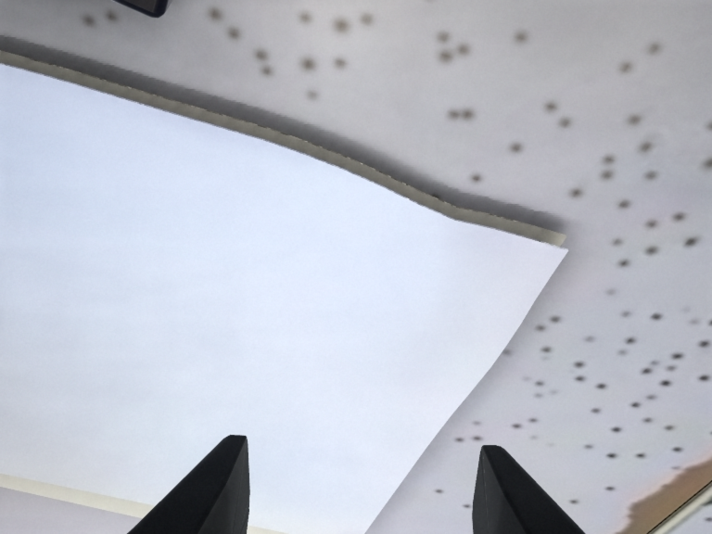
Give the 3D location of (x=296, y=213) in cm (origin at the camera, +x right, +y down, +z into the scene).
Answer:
(-1.2, -1.1, 15.5)

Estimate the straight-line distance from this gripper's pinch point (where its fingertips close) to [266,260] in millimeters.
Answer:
63

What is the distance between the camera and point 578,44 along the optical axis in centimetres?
13.0

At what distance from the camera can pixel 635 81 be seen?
13.3 cm

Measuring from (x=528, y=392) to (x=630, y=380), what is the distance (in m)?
0.03

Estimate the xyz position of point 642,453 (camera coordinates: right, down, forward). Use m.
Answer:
(0.080, 0.052, 0.212)

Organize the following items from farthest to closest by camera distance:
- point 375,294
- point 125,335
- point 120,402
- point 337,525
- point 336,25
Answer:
point 337,525, point 120,402, point 125,335, point 375,294, point 336,25

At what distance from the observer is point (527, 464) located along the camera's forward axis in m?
0.22

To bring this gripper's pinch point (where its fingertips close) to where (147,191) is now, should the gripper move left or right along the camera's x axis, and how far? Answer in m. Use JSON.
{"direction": "left", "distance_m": 0.044}

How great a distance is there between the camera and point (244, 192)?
0.15 meters

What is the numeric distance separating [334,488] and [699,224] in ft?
0.43

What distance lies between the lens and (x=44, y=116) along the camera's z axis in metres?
0.14

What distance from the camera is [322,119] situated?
14.6 cm

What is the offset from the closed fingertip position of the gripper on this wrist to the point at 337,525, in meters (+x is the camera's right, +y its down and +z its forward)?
(-0.007, 0.052, 0.130)

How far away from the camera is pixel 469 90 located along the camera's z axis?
0.453 ft

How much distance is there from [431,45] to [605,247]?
0.196 feet

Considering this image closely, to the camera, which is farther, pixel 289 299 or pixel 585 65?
pixel 289 299

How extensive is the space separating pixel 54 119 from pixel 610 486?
0.18m

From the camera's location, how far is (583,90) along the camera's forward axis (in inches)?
5.35

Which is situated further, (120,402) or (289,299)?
(120,402)

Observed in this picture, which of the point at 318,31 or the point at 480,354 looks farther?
the point at 480,354

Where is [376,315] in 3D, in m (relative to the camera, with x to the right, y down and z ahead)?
(0.005, 0.011, 0.174)

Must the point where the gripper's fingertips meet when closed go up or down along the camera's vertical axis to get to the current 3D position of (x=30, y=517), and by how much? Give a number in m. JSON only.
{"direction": "down", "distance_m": 0.062}

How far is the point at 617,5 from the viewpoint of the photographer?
12.4 centimetres

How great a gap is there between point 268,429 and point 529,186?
10.4cm

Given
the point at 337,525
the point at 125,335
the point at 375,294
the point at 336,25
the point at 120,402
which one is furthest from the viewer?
the point at 337,525

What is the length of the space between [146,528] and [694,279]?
0.13m
